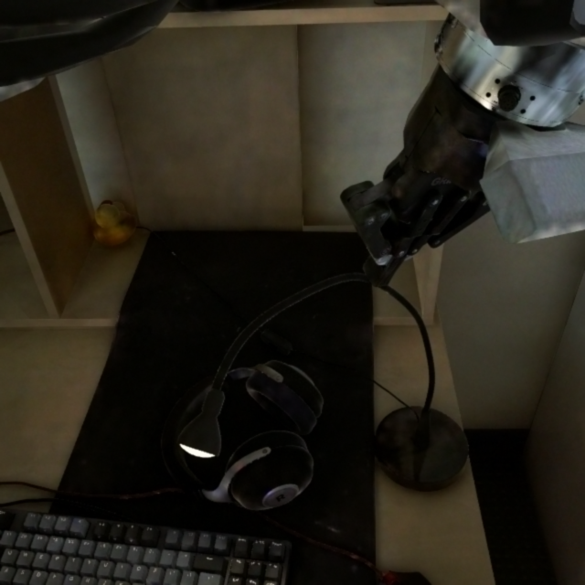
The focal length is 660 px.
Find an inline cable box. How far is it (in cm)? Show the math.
Location: (271, 340)
Edge pixels: (262, 333), (289, 350)
Span in the image = sqrt((289 - 262)^2 + (350 - 333)^2) = 32 px
Actual span: about 5.0 cm
Distance = focal length * actual span / span in the image = 660 * 5.0 / 32 = 103.1 cm
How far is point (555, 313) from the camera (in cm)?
140.0
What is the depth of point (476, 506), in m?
0.80
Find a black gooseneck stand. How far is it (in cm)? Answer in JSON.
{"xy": [435, 468], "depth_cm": 82.1}
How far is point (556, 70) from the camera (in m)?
0.32
